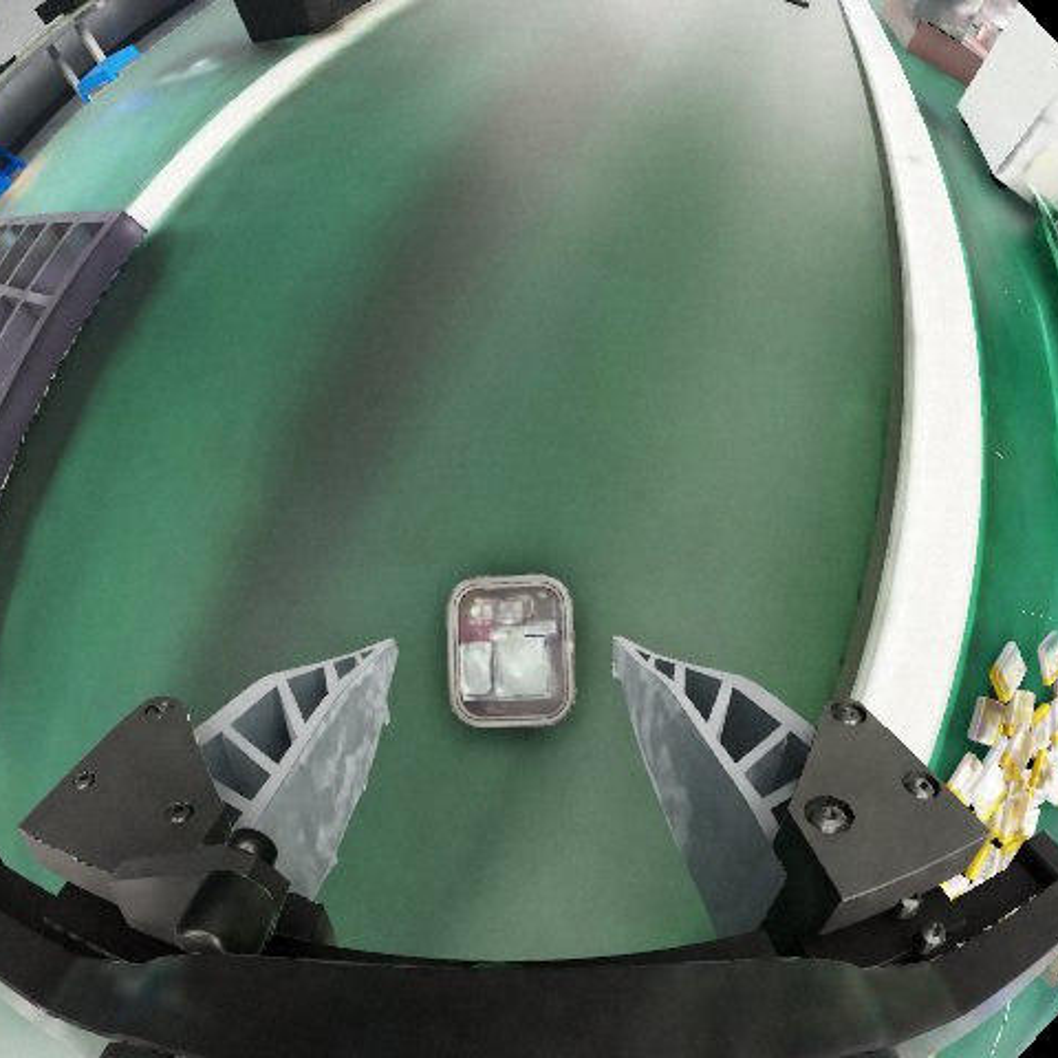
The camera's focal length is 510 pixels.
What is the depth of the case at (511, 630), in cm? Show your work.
Actual size ~ 4.3 cm
Edge pixels: (511, 575), (511, 726)
Size in the image = 726 - 575 = 151 px
Distance = focal length * actual size / size in the image = 510 * 4.3 / 151 = 14.5 cm
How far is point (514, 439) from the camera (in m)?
0.162
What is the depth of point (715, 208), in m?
0.182
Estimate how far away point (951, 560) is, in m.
0.133
